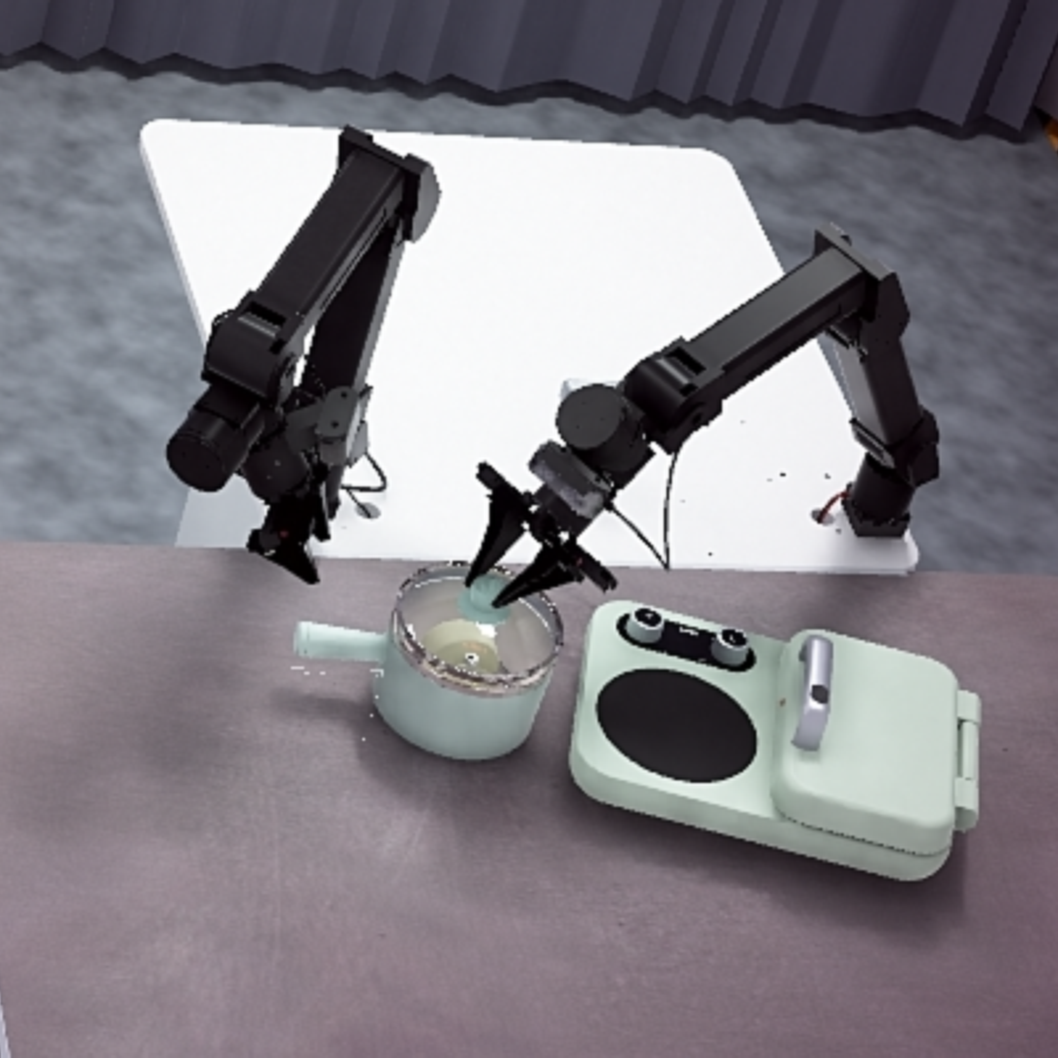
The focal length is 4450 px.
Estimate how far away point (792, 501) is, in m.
4.503
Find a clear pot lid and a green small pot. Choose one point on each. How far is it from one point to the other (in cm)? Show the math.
Clear pot lid: pixel (527, 630), depth ≈ 405.8 cm
Green small pot: pixel (445, 720), depth ≈ 405.2 cm
Gap across the image ≈ 11.1 cm
Depth gap = 405.8 − 405.2 = 0.6 cm
Distance = √(gap across the image² + depth gap²) = √(11.1² + 0.6²) = 11.1 cm
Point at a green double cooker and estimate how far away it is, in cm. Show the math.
Location: (771, 763)
Opposite edges: (579, 681), (978, 785)
Apparent size = √((978 − 579)² + (785 − 681)²) = 412 px
Real size ≈ 37.8 cm
Distance from the camera = focal length × real size ÷ apparent size = 4450 × 37.8 ÷ 412 = 408.3 cm
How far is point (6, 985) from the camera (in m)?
3.729
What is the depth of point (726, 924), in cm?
399.2
